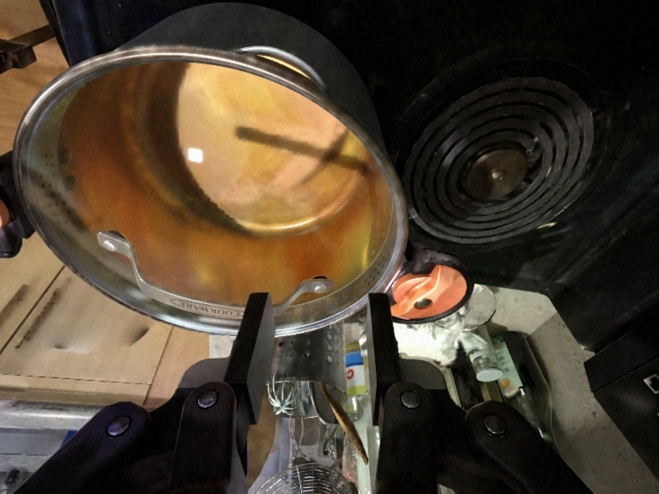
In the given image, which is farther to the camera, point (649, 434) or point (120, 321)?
point (120, 321)

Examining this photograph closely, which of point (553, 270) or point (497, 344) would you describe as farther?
point (497, 344)

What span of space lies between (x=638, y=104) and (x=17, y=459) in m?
1.848

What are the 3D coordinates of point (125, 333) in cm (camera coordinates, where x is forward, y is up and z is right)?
(108.6, -26.8, -62.7)

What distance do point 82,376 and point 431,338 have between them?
3.177 feet

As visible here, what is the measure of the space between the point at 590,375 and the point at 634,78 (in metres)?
0.313

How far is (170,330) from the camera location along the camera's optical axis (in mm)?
1122

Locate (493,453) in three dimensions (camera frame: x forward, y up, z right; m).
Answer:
(0.070, -0.043, 0.035)

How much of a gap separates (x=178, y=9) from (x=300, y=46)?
12.7 cm

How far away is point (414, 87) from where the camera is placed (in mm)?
294

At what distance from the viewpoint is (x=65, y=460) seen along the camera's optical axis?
0.237 feet

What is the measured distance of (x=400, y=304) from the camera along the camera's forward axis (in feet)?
0.822

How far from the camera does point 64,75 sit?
0.492ft

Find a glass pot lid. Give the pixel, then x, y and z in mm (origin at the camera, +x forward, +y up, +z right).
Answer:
(127, 153), at (164, 43, -94)

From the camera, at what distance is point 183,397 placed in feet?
0.294

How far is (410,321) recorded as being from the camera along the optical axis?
0.269 meters

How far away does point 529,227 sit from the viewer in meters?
0.392

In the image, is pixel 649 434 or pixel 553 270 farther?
pixel 553 270

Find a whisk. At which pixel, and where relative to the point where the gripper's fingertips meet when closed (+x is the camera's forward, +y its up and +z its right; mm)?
[283, 409], offset (229, -145, -43)
